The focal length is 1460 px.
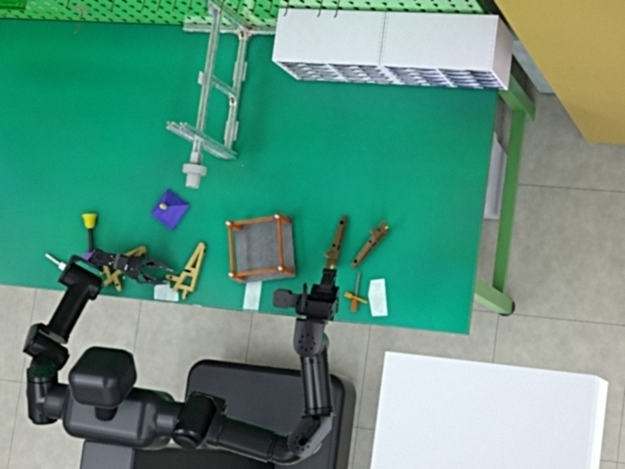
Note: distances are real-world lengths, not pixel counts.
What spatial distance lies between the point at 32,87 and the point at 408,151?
4.308ft

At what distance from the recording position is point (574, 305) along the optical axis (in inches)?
193.97

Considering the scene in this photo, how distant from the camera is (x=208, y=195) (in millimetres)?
4529

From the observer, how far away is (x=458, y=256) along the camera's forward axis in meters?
4.235

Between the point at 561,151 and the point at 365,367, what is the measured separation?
101.3 centimetres

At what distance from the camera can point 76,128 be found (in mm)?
4723

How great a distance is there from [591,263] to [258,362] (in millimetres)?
1238

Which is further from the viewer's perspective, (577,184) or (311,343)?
(577,184)

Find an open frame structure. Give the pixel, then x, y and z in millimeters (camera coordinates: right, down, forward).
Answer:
[274, 240], at (-114, 19, 4420)

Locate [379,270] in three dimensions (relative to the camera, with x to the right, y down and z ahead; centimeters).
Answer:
(19.9, 10.5, 430.6)

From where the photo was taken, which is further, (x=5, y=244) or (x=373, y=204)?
(x=5, y=244)

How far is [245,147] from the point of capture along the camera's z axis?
4.515m

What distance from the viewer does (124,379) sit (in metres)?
3.796

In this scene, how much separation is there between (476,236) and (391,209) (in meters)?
0.273

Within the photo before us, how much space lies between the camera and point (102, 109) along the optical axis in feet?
15.428

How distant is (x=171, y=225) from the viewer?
4.539 meters

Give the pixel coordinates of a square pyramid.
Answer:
(170, 212)

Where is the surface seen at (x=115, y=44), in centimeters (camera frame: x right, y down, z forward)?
(-63.7, -61.5, 472.7)

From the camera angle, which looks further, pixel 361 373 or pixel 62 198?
pixel 361 373

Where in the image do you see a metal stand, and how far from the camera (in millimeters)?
(225, 152), 4431 millimeters
